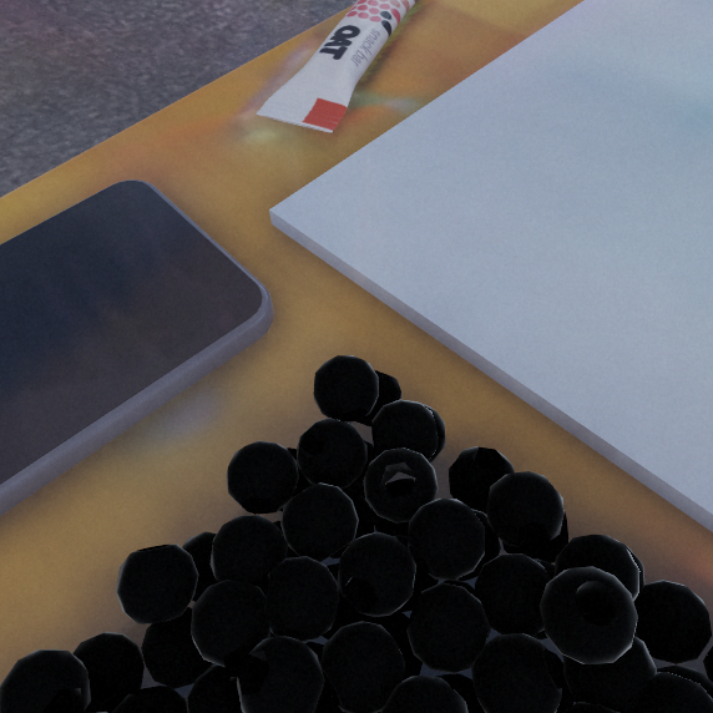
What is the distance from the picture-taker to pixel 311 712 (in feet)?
0.349

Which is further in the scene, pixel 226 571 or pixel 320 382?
pixel 320 382

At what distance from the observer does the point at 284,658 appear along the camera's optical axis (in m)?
0.106

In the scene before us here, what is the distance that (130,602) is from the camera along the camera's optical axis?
0.114 metres

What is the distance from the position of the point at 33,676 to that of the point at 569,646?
0.274 feet

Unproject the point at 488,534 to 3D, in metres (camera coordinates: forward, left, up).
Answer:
(0.131, -0.025, -0.035)

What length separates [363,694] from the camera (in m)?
0.106

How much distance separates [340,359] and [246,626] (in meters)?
0.055

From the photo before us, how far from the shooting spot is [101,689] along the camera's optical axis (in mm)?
124

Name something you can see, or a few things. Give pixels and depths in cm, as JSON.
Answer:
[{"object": "black faceted ball", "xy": [581, 643], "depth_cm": 9.8}]

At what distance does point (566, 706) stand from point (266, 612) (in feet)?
0.175

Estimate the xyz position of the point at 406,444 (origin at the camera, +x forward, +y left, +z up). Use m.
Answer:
(0.131, -0.010, -0.017)

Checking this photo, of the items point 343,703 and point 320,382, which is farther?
point 320,382

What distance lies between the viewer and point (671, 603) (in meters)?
0.121

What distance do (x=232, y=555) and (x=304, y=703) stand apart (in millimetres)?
27

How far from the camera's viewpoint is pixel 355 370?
0.138 metres

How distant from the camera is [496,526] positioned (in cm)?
12.4
